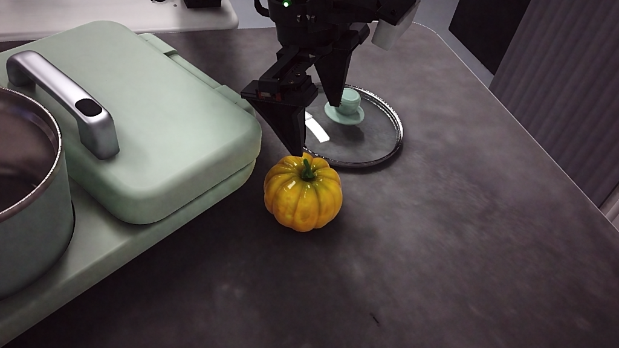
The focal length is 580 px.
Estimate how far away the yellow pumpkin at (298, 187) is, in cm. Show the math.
Real size: about 8.0 cm
Endpoints: (276, 163), (329, 221)
Size in pixels = sqrt((329 - 276)^2 + (221 - 163)^2) = 79 px
Distance from the camera = focal length * real size / size in pixels = 580 * 8.0 / 79 = 58.7 cm
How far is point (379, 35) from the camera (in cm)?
46.3
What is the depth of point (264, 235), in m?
0.585
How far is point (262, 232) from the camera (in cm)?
58.8
